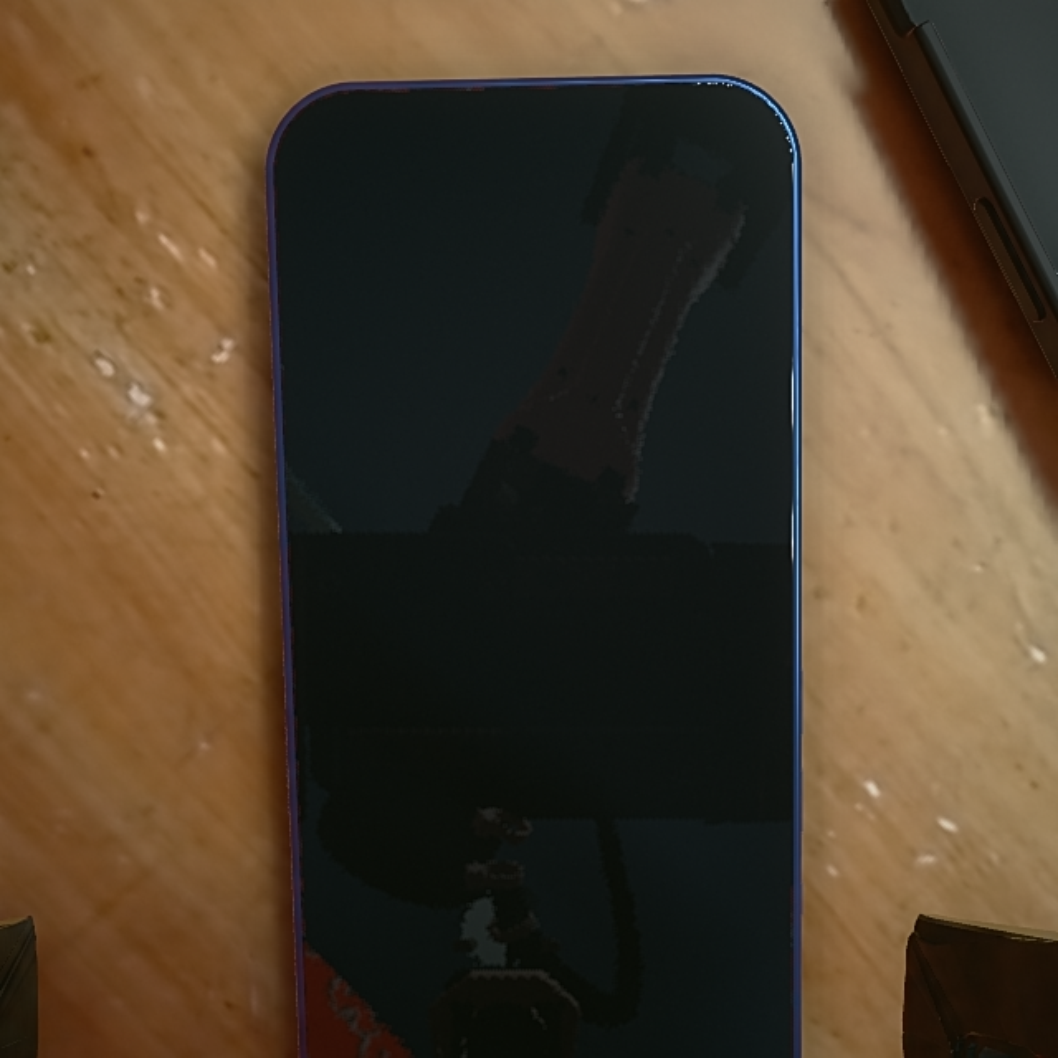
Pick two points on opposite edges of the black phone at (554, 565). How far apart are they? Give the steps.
Actual size ≈ 7.1 cm
Endpoints: (279, 567), (801, 565)
Size in pixels = sqrt((801 - 279)^2 + (567 - 565)^2) = 522 px
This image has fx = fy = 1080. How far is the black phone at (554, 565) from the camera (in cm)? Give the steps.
Distance from the camera = focal length * actual size / size in pixels = 1080 * 7.1 / 522 = 14.7 cm
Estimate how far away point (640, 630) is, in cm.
14.8
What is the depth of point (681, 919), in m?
0.152
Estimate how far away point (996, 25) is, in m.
0.145
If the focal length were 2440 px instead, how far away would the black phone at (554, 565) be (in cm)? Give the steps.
Distance from the camera = focal length * actual size / size in pixels = 2440 * 7.1 / 522 = 33.2 cm
